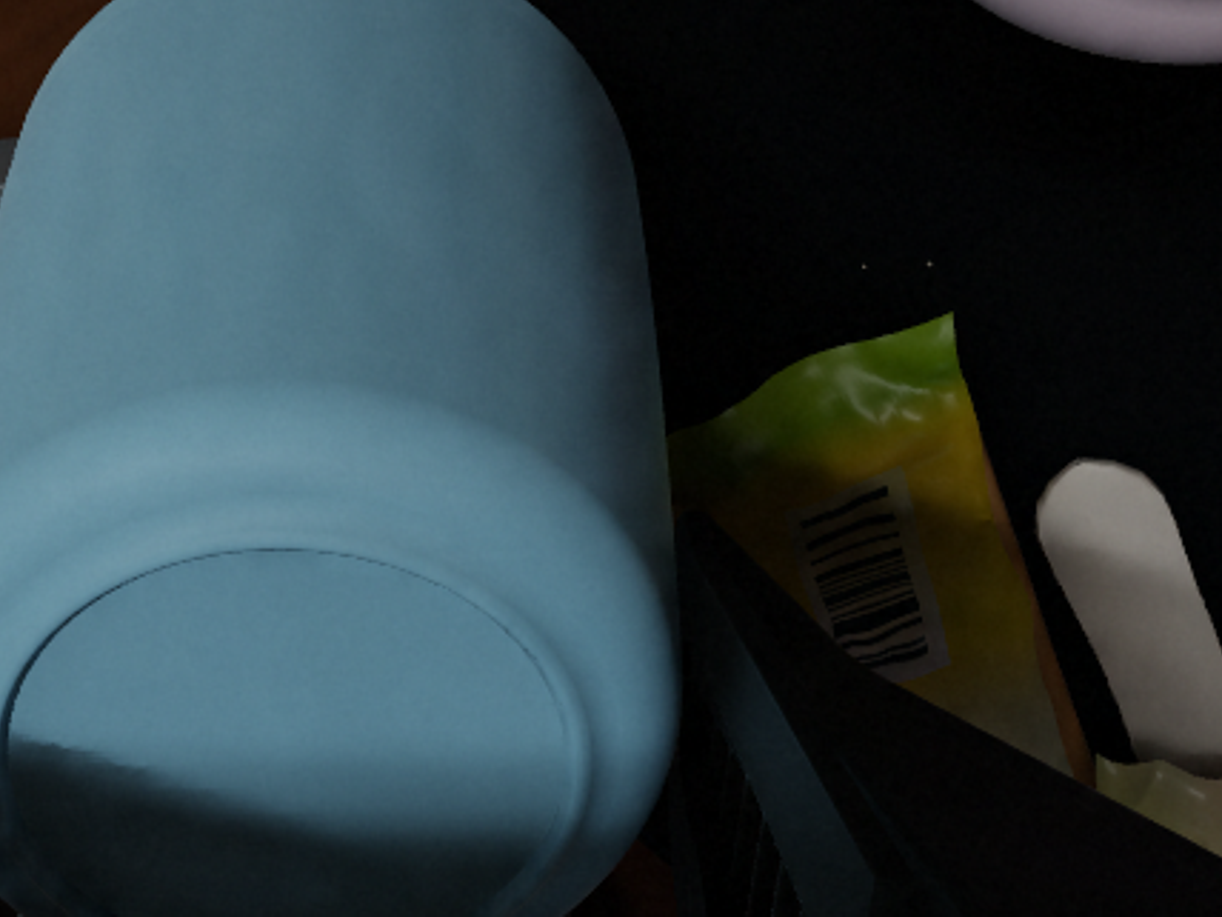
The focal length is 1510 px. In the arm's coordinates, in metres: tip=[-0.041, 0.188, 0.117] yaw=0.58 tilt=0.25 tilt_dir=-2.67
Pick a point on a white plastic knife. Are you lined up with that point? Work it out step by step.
White plastic knife: pixel (1114, 569)
Going straight down, the gripper lands at: (530, 120)
Offset right in the picture ≈ 0.095 m
Offset up in the picture ≈ -0.062 m
Picture right, in the arm's axes = (cos(yaw), sin(yaw)) = (cos(0.58), sin(0.58)) = (0.836, 0.548)
Picture up, in the arm's axes = (-sin(yaw), cos(yaw)) = (-0.548, 0.836)
Move = offset right * picture right + offset up * picture up = 0.095 * (0.836, 0.548) + (-0.062) * (-0.548, 0.836) = (0.113, 0.000) m
Target = tip + move = (-0.041, 0.188) + (0.113, 0.000) = (0.072, 0.188) m
Distance to move = sqrt(0.113^2 + 0.000^2) = 0.113 m
Lined up (within 0.02 m)? 0.113 >= 0.02, so no
